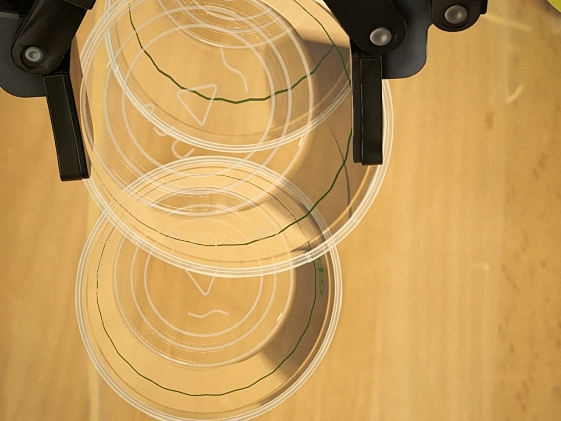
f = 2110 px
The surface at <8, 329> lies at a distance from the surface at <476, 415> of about 16.6 centimeters.
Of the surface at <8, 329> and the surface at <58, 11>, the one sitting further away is the surface at <8, 329>.
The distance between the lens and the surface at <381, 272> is 74.0 centimeters.
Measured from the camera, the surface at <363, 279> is 74.0 centimeters away.
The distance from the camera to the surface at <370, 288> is 74.0 centimeters.
